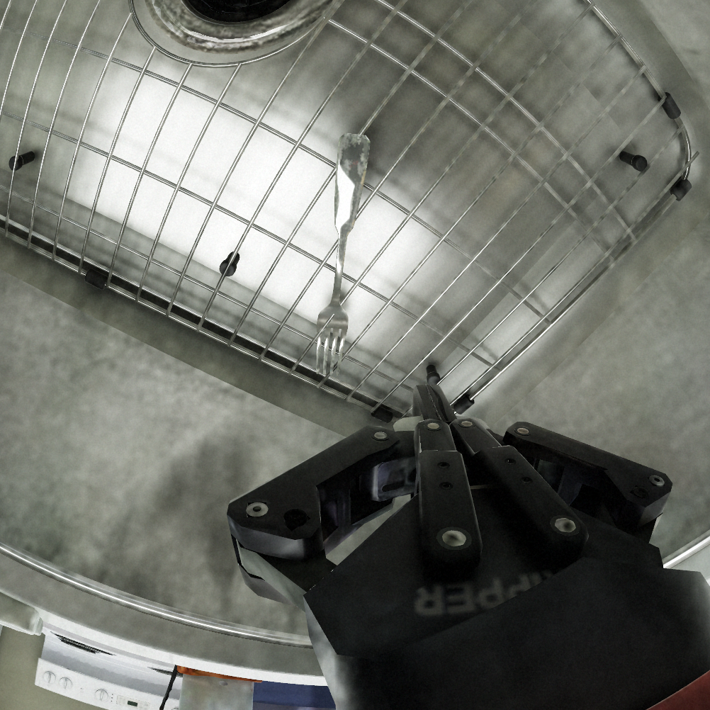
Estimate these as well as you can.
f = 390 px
<question>Let me know the depth of the fork seen at (x=358, y=144).</question>
<answer>Approx. 203mm</answer>
<question>Between point (x=512, y=634) and the fork seen at (x=358, y=144), how far is it?</question>
<answer>Approx. 227mm</answer>
<question>What distance is point (x=125, y=190) from the camera at?</question>
<answer>Approx. 234mm</answer>
